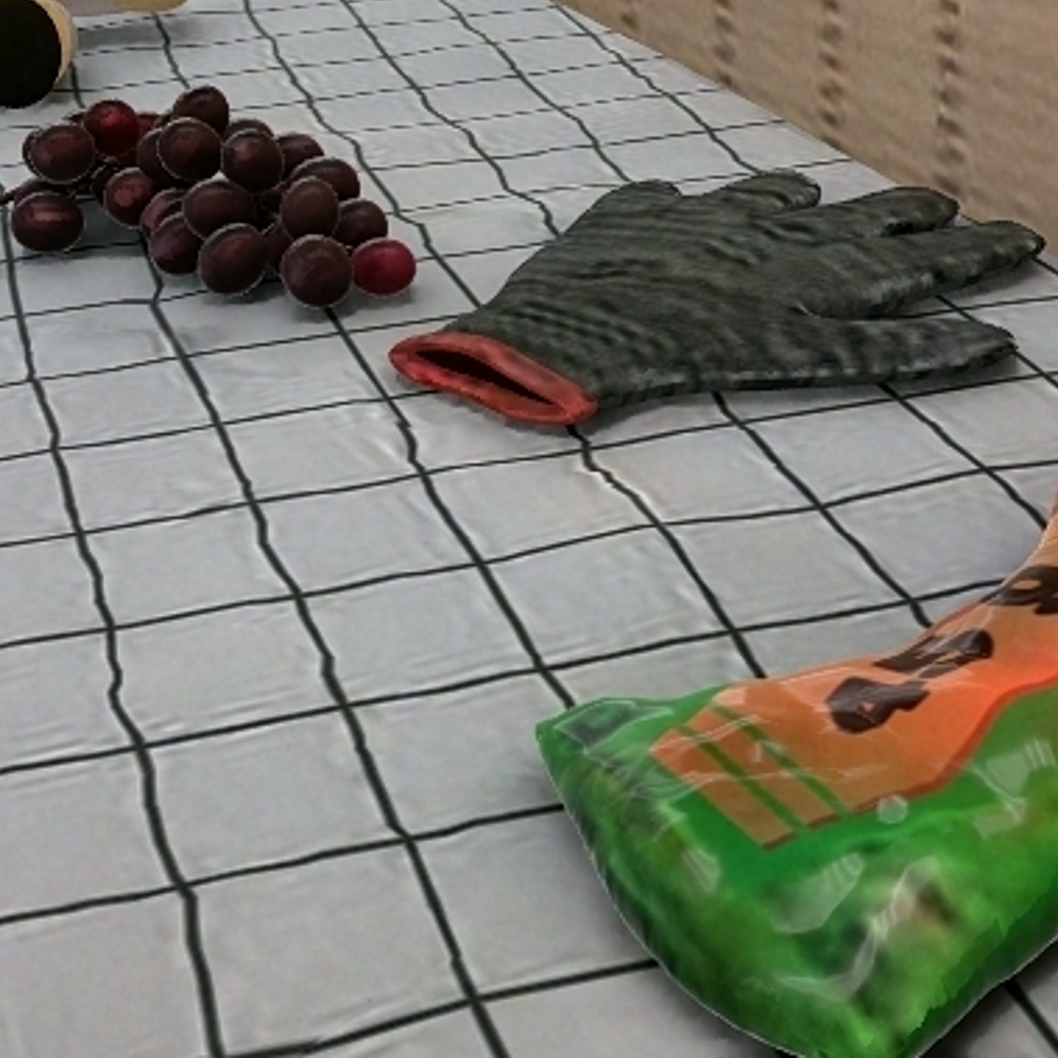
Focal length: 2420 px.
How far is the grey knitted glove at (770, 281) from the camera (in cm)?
64.6
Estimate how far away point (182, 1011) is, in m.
0.361
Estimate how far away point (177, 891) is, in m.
0.390
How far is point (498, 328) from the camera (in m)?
0.582
